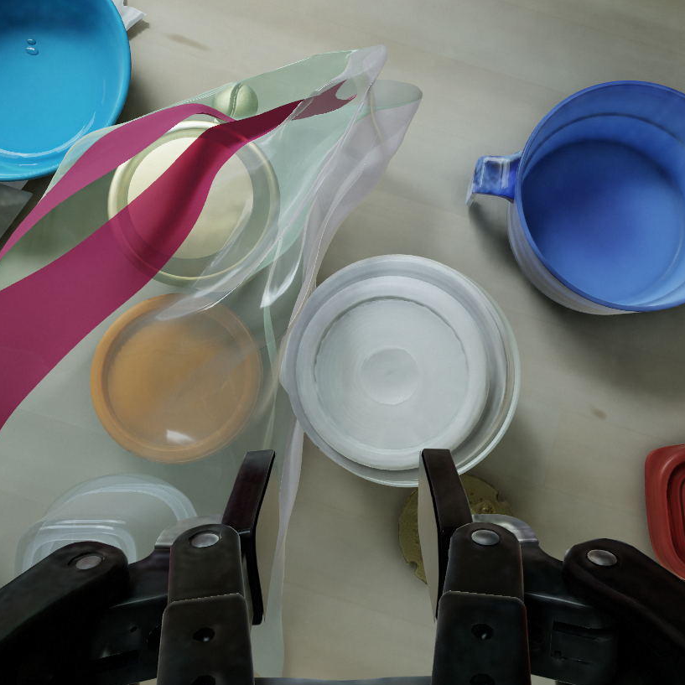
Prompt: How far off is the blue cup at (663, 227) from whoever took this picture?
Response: It's roughly 361 millimeters from the lens.

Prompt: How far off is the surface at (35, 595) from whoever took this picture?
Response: It's roughly 106 millimeters from the lens.

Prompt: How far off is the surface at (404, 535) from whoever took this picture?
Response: It's roughly 344 millimeters from the lens.

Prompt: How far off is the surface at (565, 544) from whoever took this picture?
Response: It's roughly 346 millimeters from the lens.

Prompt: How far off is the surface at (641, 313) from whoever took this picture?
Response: It's roughly 360 millimeters from the lens.

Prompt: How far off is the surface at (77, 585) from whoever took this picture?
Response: It's roughly 108 millimeters from the lens.

